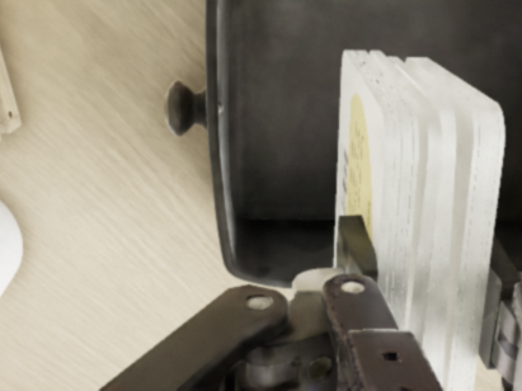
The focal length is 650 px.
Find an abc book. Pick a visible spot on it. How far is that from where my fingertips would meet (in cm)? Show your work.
Where the fingertips would meet: at (405, 249), depth ≈ 17.3 cm
Abc book: at (468, 113), depth ≈ 13.6 cm
Forward = object depth − fingertip depth = 13.6 − 17.3 = -3.7 cm
Right of the fingertips ≈ 0.7 cm
Down from the fingertips ≈ -3.2 cm
Straight-line distance = √(forward² + right² + down²) = √((-3.7)² + 0.7² + (-3.2)²) = 4.9 cm
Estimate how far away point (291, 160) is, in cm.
30.8
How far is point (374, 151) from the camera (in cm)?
14.6
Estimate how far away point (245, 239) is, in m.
0.299
